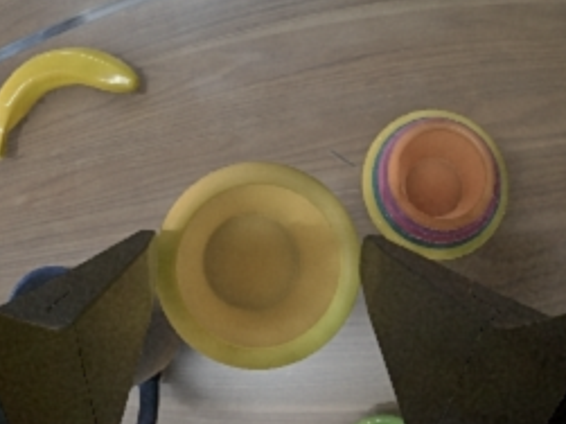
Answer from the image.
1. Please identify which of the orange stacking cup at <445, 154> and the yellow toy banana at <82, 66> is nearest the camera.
orange stacking cup
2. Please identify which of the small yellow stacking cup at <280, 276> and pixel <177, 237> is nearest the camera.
pixel <177, 237>
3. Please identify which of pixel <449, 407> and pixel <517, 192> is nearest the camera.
pixel <449, 407>
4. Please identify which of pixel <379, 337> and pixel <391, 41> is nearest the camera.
pixel <379, 337>
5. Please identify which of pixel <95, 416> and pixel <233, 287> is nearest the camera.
pixel <95, 416>
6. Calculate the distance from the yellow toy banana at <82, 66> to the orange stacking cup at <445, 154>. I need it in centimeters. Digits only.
29.0
